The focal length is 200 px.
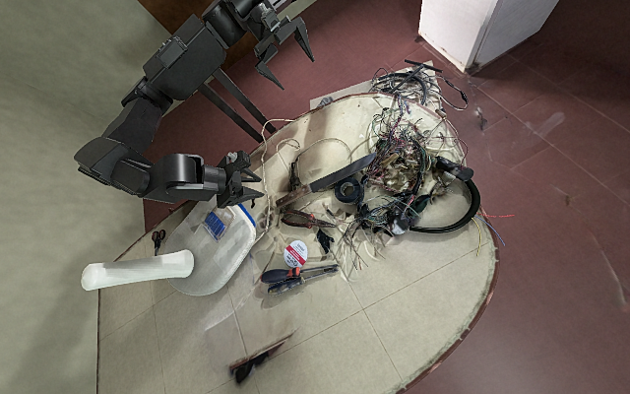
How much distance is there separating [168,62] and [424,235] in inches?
34.09

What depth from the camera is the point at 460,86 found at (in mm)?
1632

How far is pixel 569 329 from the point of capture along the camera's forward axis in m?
1.096

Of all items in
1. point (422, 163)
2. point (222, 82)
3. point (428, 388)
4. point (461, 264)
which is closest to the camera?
point (461, 264)

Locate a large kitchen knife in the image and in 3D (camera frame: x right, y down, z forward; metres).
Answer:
[368, 161], at (0.139, -0.093, 0.529)

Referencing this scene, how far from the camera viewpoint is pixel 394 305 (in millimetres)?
452

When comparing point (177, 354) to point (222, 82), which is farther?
point (222, 82)

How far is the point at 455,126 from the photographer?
1.564 m

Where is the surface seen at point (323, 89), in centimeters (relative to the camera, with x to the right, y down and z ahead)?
(8.6, -110.7, 209.5)

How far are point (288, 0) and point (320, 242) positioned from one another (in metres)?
0.632

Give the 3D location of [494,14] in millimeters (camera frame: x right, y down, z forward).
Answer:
(1058, -1075, 1202)

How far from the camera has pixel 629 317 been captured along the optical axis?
1.038 metres

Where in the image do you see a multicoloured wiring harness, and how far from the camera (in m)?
(456,170), 0.460 m

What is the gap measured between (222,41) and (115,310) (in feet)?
3.405

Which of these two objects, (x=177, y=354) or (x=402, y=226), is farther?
(x=177, y=354)

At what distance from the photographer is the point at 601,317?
3.506ft

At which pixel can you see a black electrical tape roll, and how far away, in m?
(338, 192), 0.545 m

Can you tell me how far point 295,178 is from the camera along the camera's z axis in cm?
60.4

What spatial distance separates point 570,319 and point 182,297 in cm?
189.2

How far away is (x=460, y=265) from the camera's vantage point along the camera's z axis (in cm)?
43.1
